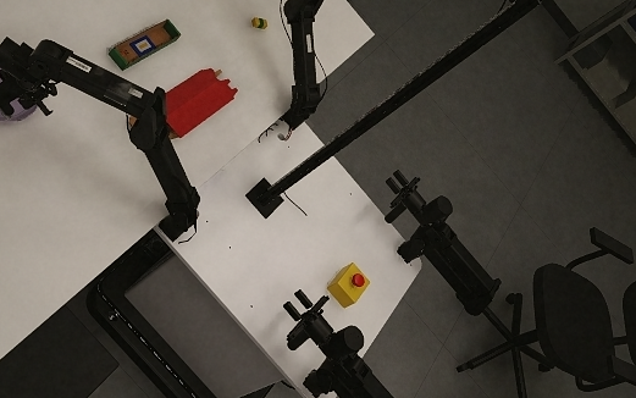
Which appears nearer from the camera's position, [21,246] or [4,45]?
[4,45]

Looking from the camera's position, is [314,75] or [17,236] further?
[314,75]

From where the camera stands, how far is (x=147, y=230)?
5.961ft

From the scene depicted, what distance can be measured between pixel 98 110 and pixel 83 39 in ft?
0.697

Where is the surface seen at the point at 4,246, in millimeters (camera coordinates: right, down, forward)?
(-678, 102, 1587)

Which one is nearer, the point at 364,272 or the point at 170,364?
the point at 364,272

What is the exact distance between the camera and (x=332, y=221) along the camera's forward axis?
7.358 feet

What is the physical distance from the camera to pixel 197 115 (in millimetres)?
2022

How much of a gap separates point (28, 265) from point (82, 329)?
0.372 m

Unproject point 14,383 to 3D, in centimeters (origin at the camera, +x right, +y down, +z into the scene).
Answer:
(-72.8, 44.3, 176.4)

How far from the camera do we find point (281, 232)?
2103 mm

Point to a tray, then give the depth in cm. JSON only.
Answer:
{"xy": [161, 32], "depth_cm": 210.6}

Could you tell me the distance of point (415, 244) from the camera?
2283mm

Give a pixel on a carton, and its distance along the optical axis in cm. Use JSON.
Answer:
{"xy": [194, 106], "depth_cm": 202.9}

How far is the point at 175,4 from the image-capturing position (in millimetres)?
2188

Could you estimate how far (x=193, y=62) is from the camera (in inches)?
84.09

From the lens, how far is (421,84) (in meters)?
1.630

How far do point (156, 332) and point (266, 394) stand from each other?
53.5cm

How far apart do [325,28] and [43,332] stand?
1.375m
